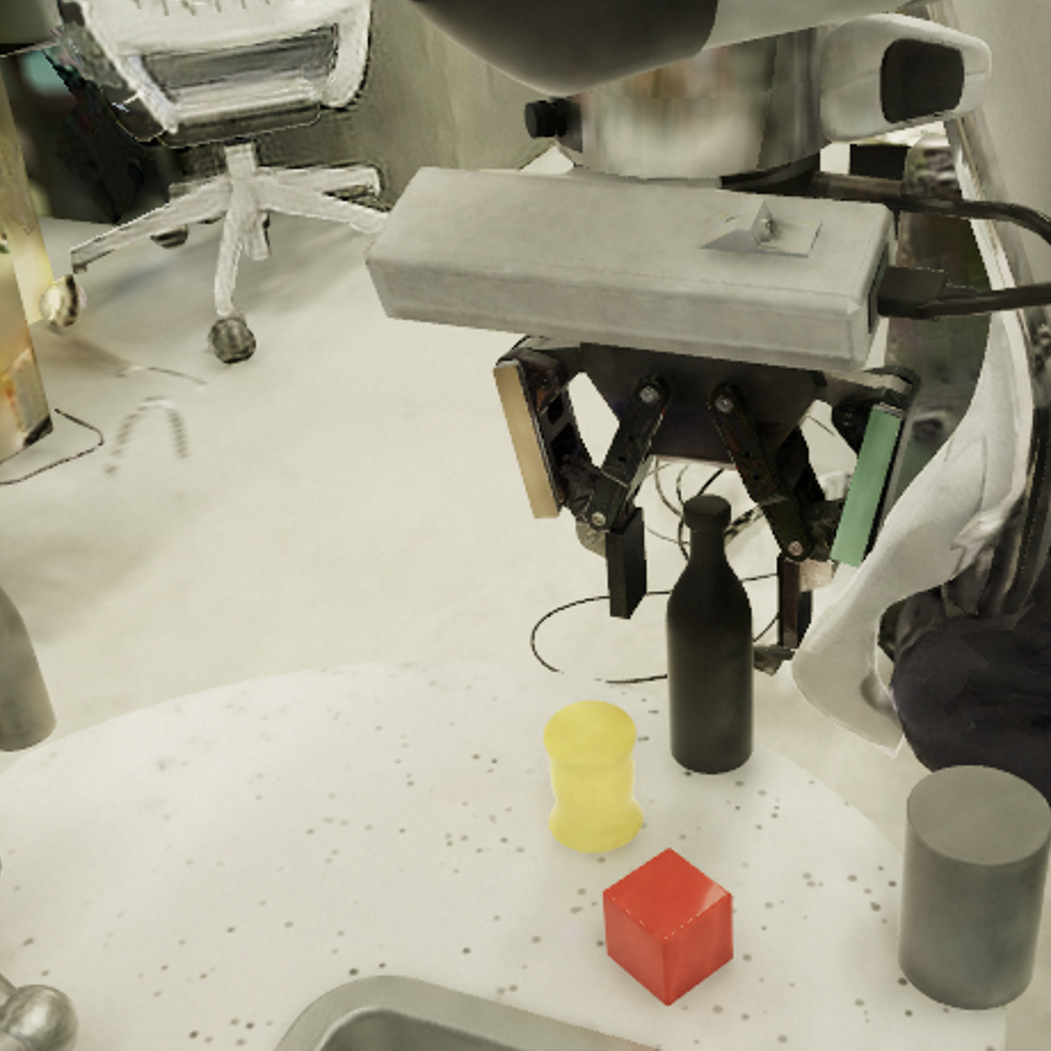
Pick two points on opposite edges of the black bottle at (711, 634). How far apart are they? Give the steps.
Physical size ≈ 3.2 cm
Endpoints: (665, 634), (753, 634)
Apparent size = 753 - 665 = 88 px
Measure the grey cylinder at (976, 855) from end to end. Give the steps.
Physical size ≈ 7.4 cm
Endpoints: (966, 1009), (982, 768)
Apparent size = sqrt((982 - 966)^2 + (1009 - 768)^2) = 242 px
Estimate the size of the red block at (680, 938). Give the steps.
Physical size ≈ 4.0 cm
Endpoints: (630, 872), (708, 976)
Apparent size = sqrt((708 - 630)^2 + (976 - 872)^2) = 130 px
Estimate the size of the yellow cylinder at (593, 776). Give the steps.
Physical size ≈ 5.4 cm
Endpoints: (589, 699), (597, 851)
Apparent size = sqrt((597 - 589)^2 + (851 - 699)^2) = 152 px
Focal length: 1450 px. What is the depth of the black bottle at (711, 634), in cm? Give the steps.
Depth = focal length * physical size / apparent size = 1450 * 3.2 / 88 = 52.7 cm
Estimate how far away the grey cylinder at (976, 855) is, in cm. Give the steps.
Depth = focal length * physical size / apparent size = 1450 * 7.4 / 242 = 44.3 cm
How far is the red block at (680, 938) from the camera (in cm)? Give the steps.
Depth = focal length * physical size / apparent size = 1450 * 4.0 / 130 = 44.6 cm
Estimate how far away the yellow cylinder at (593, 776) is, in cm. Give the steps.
Depth = focal length * physical size / apparent size = 1450 * 5.4 / 152 = 51.5 cm
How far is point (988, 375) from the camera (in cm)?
65.4
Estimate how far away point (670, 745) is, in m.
0.553
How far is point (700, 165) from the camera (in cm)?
40.0
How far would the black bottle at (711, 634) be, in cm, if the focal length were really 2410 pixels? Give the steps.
Depth = focal length * physical size / apparent size = 2410 * 3.2 / 88 = 87.6 cm
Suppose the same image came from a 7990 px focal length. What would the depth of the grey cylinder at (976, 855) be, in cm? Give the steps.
Depth = focal length * physical size / apparent size = 7990 * 7.4 / 242 = 244.3 cm
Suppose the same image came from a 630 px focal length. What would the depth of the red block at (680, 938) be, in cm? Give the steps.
Depth = focal length * physical size / apparent size = 630 * 4.0 / 130 = 19.4 cm
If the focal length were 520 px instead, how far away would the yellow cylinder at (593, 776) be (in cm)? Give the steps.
Depth = focal length * physical size / apparent size = 520 * 5.4 / 152 = 18.5 cm
